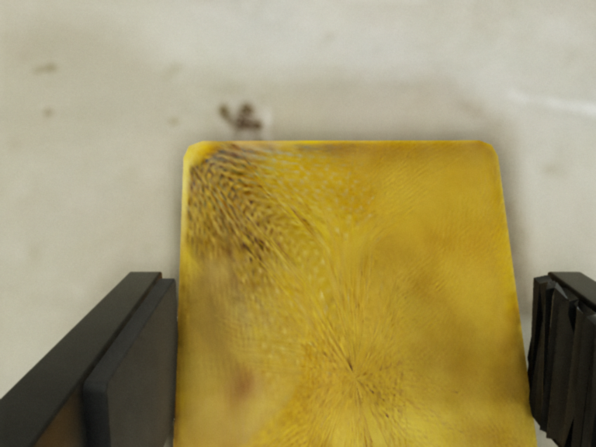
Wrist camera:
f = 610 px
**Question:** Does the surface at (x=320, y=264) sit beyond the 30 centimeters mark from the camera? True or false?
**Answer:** false

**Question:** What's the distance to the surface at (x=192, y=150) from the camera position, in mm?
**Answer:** approximately 136 millimeters

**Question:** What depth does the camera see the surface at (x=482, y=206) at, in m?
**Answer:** approximately 0.135 meters

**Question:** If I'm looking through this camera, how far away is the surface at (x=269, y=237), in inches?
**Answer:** approximately 5.1 inches

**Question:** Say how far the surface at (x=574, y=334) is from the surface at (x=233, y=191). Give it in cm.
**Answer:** approximately 7.3 centimeters

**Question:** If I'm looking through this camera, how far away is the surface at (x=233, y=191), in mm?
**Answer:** approximately 134 millimeters

